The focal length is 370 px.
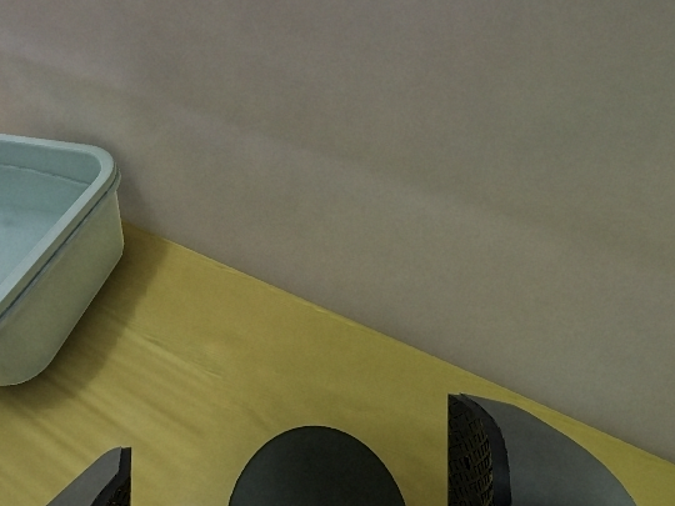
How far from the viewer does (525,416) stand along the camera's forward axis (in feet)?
0.261

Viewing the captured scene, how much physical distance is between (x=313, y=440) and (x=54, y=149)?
0.822ft

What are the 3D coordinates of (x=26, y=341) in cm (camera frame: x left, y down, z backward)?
(16.9, 4.8, -18.6)

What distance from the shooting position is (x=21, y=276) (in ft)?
0.540

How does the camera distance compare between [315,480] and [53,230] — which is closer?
[315,480]

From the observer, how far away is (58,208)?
27.0cm

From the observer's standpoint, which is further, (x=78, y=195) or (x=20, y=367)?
(x=78, y=195)

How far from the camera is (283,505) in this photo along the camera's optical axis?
133 millimetres

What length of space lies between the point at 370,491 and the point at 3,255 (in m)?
0.305

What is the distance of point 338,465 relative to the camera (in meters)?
0.143

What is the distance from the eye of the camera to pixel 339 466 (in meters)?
0.143

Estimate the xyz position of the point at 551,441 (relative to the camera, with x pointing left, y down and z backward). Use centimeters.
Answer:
(-3.6, 3.2, -7.2)

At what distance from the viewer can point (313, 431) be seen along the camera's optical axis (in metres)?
0.149

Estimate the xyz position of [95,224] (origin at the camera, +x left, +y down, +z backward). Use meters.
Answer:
(0.155, -0.019, -0.218)

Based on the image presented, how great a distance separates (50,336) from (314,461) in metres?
0.177

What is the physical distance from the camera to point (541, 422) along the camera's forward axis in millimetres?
78

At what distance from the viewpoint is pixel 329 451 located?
146 mm

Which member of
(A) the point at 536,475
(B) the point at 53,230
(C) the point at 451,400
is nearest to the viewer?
(A) the point at 536,475

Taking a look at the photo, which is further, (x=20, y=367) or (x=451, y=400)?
(x=20, y=367)

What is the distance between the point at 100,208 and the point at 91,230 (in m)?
0.017

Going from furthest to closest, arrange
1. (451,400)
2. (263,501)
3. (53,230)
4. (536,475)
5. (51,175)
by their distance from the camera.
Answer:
(51,175), (53,230), (263,501), (451,400), (536,475)

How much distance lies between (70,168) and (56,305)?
0.104 metres

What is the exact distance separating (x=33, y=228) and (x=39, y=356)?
13.6 centimetres
